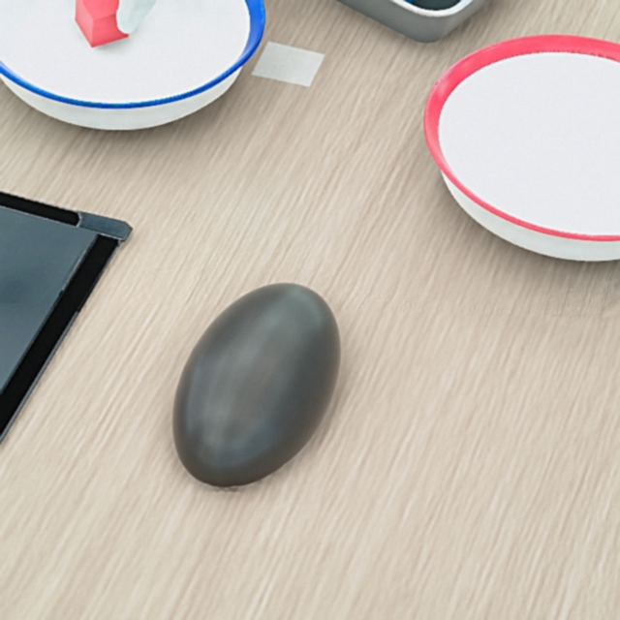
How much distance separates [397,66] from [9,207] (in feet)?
0.706

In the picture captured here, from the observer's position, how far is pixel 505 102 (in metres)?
0.970

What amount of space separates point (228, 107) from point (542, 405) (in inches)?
9.07

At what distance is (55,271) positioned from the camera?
0.883 m

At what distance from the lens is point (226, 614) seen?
0.768 meters

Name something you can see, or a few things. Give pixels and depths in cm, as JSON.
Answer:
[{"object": "mouse", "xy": [280, 343], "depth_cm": 82.0}]

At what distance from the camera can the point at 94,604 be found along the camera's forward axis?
2.518 feet

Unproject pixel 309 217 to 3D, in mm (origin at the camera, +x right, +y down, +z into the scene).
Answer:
(0, -42, 925)

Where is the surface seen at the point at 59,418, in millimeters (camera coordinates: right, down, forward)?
(-103, 45, 831)

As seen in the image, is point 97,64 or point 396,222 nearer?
point 396,222

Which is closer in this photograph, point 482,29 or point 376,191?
point 376,191

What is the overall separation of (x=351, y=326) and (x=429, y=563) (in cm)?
13.0

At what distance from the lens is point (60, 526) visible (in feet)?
2.599

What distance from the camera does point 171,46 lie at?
0.998m

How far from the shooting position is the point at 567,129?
97.0 cm

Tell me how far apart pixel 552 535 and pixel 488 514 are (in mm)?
27

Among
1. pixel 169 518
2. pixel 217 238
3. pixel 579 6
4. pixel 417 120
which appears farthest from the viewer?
pixel 579 6

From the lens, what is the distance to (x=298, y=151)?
0.956 metres
